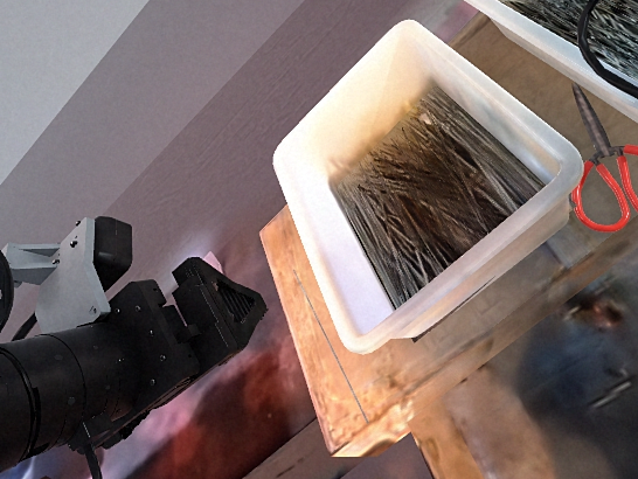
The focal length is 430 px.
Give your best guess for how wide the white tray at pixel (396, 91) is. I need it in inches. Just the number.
12.7
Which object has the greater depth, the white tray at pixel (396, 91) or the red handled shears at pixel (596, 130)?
white tray
